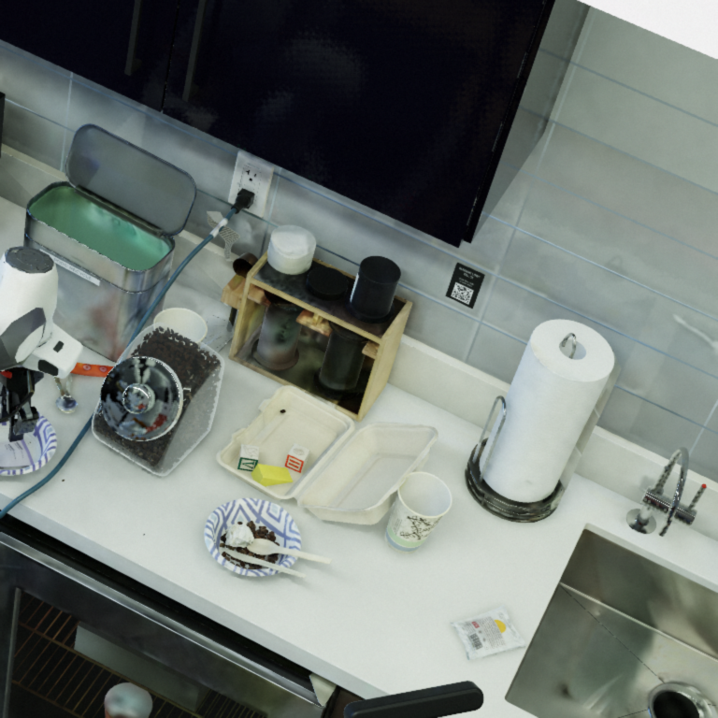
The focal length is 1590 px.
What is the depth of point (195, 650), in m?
2.401
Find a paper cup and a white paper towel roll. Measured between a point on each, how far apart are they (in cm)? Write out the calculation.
Paper cup: pixel (418, 521), depth ≈ 245.8 cm
White paper towel roll: pixel (568, 389), depth ≈ 243.5 cm
Difference in the image plane ≈ 30.7 cm
Depth difference = 245.8 − 243.5 = 2.3 cm
Distance = √(difference in the image plane² + depth difference²) = √(30.7² + 2.3²) = 30.8 cm
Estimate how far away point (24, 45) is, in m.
2.262
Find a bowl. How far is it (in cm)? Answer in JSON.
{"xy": [227, 517], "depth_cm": 248.0}
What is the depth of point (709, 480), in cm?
265.5
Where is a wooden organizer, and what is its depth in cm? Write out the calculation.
Location: (255, 275)
Opposite edges: (223, 287), (392, 365)
Apparent size = √((392 − 223)² + (365 − 287)²) = 186 px
Actual size ≈ 31.5 cm
Depth = focal length × actual size ÷ apparent size = 1590 × 31.5 ÷ 186 = 269.3 cm
